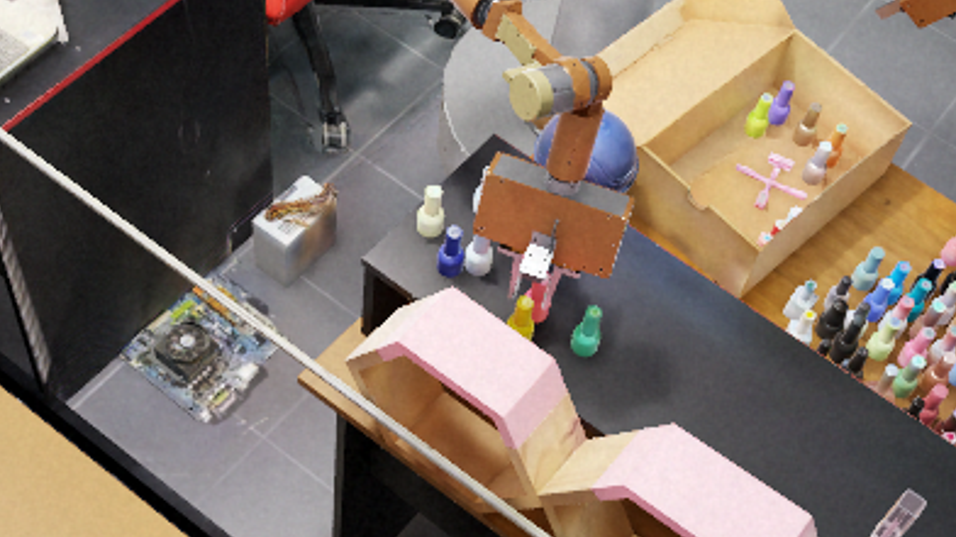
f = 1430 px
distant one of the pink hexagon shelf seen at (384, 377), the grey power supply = the grey power supply
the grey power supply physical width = 0.7 feet
